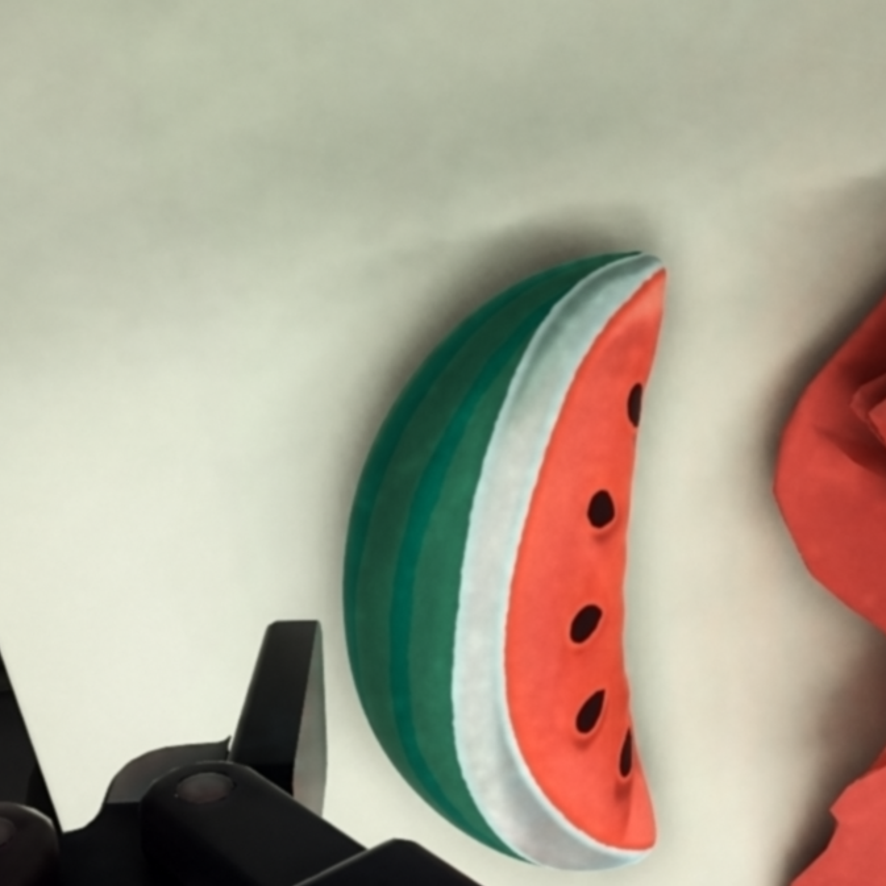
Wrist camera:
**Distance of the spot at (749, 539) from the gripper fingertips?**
About 106 millimetres

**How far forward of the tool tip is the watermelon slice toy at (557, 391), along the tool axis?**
About 55 millimetres

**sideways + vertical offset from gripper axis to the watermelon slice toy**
7 millimetres to the left, 22 millimetres up

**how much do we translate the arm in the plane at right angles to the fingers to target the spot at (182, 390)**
80 millimetres to the left, 13 millimetres up

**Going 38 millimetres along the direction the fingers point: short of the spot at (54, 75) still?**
Yes

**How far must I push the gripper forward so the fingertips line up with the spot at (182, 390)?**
About 93 millimetres

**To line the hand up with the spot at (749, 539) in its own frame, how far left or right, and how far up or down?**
41 millimetres to the right, 21 millimetres down

